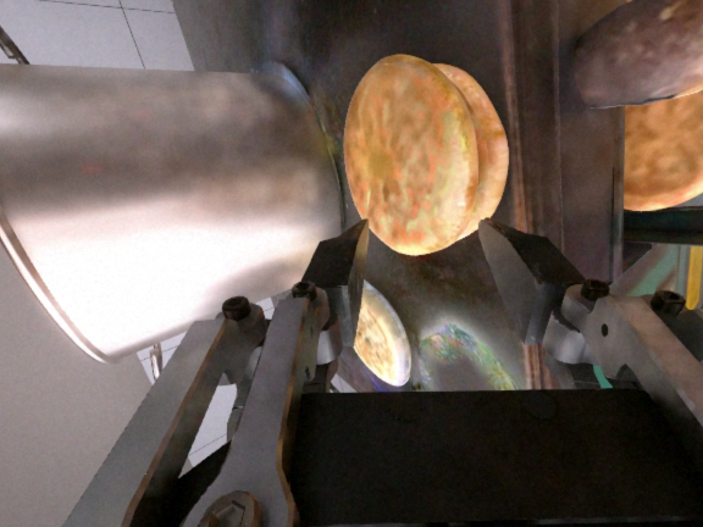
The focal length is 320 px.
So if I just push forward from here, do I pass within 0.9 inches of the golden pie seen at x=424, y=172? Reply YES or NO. YES
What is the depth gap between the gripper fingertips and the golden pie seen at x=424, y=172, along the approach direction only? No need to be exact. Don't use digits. two inches
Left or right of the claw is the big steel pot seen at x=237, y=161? left
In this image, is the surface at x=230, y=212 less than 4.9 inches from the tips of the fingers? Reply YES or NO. NO
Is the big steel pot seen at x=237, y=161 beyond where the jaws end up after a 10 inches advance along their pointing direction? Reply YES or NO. NO
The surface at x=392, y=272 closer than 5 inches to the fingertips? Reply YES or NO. NO
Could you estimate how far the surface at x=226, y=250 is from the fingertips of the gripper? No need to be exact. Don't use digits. nine inches
